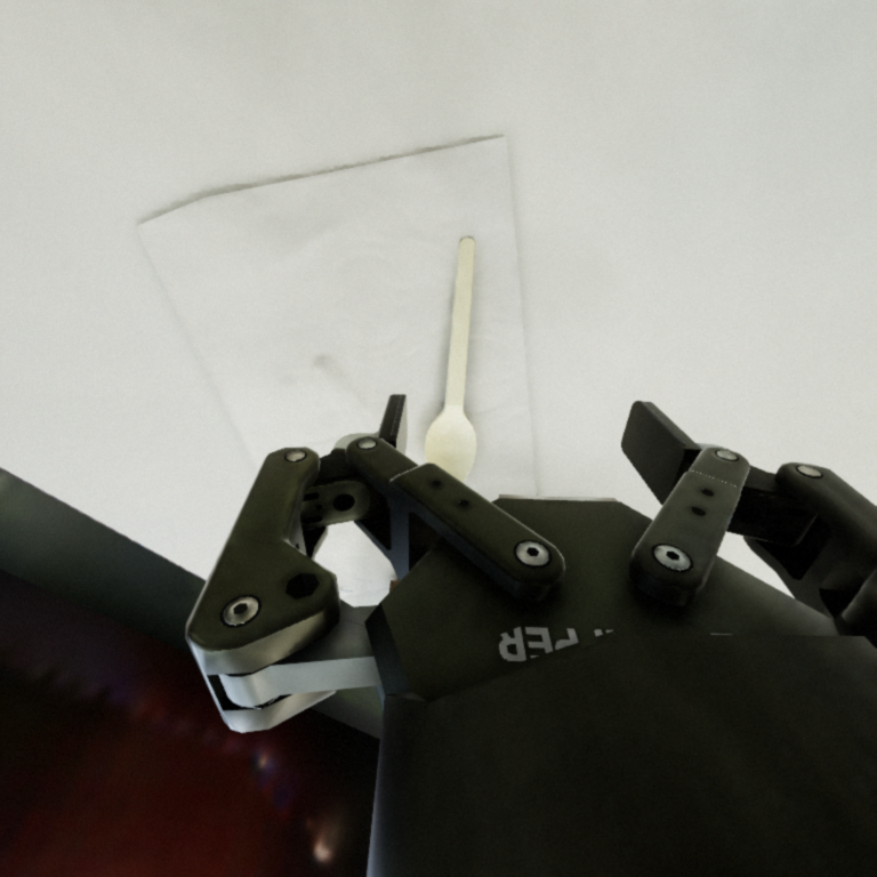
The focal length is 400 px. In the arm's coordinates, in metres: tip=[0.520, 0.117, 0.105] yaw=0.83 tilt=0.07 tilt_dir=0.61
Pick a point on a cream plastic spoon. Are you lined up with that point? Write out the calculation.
Cream plastic spoon: at (453, 456)
Where the gripper would land: (486, 350)
Error right in the image ≈ -0.015 m
Error up in the image ≈ -0.069 m
Image right, in the arm's axes = (cos(yaw), sin(yaw)) = (cos(0.83), sin(0.83)) = (0.675, 0.738)
Image up, in the arm's axes = (-sin(yaw), cos(yaw)) = (-0.738, 0.675)
Move = error right * image right + error up * image up = -0.015 * (0.675, 0.738) + (-0.069) * (-0.738, 0.675) = (0.041, -0.058) m
Goal = tip + move = (0.520, 0.117) + (0.041, -0.058) = (0.561, 0.059) m
Distance to move = sqrt(0.041^2 + (-0.058)^2) = 0.071 m
Lined up (within 0.02 m)? 0.071 >= 0.02, so no
